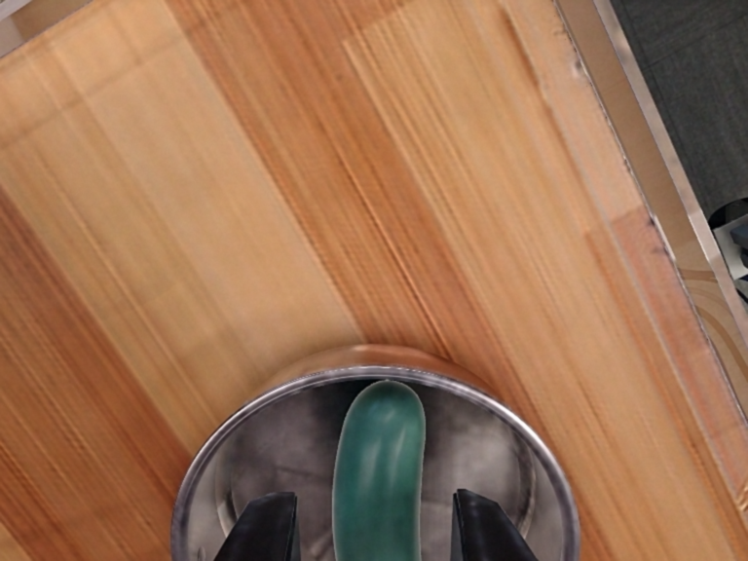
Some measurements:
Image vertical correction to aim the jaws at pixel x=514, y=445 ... up
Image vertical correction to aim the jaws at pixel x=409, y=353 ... up
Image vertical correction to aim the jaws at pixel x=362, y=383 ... up
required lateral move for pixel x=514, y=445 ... right
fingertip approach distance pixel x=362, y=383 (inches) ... 0.9
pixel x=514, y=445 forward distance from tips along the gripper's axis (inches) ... 0.9
